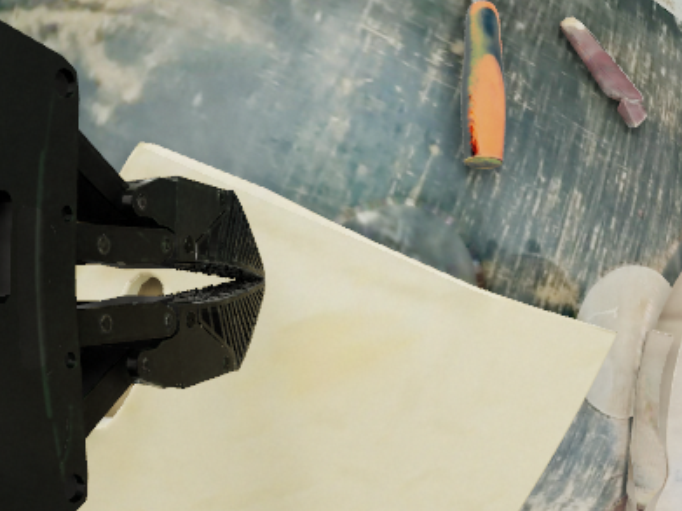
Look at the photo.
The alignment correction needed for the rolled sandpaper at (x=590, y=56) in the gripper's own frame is 20 cm to the right and 18 cm up.
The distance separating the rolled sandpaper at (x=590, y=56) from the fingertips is 33 cm.
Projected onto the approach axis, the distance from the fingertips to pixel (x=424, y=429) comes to 8 cm.
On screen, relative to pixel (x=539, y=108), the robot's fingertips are lower.
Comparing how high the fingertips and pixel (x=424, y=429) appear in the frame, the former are higher.
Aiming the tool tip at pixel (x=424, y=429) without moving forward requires 7 cm to the right and 9 cm down.
